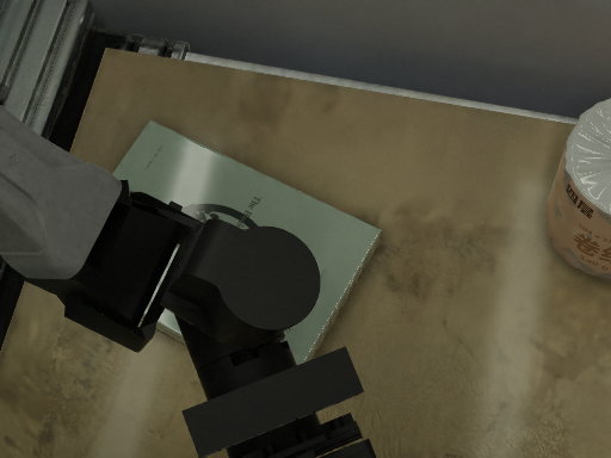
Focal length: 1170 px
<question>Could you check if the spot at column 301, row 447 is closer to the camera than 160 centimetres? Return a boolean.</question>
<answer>true</answer>
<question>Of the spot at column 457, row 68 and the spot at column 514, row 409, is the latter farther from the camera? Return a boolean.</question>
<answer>false</answer>
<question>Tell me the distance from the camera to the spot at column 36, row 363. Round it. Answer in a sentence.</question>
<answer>From the look of it, the spot at column 36, row 363 is 90 centimetres from the camera.</answer>
